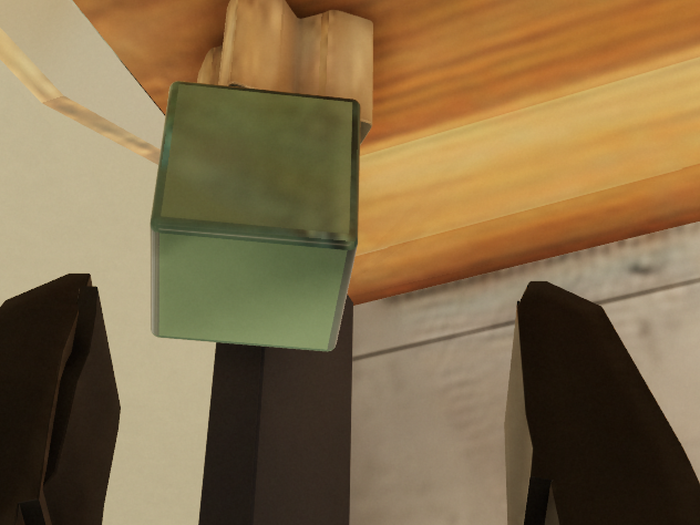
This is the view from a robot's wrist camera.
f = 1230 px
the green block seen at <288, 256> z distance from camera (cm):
17.7
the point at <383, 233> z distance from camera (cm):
25.9
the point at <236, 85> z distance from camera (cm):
19.2
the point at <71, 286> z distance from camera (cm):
15.1
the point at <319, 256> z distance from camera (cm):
17.7
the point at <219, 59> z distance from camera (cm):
21.6
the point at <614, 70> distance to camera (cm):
22.1
